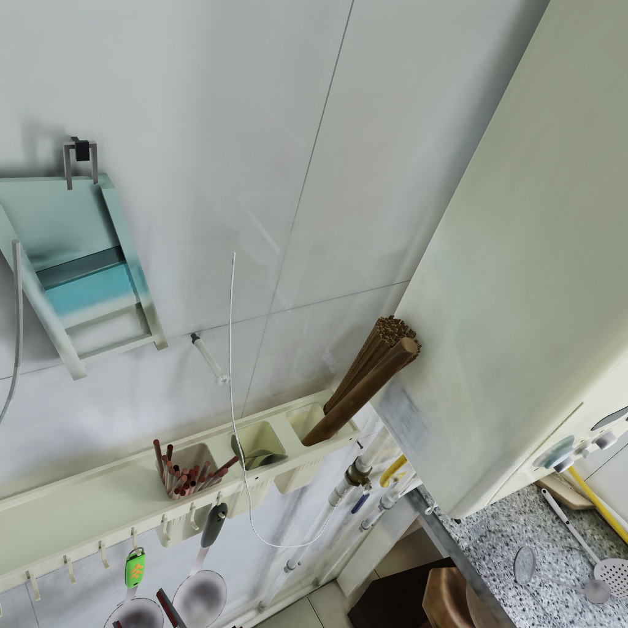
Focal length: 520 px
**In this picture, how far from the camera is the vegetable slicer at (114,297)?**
About 43.1 cm.

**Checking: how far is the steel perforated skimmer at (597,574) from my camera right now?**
About 138.8 cm.

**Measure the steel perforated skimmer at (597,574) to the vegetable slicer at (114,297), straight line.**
About 150.5 cm.

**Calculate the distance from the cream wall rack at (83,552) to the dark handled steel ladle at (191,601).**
About 38.8 cm.

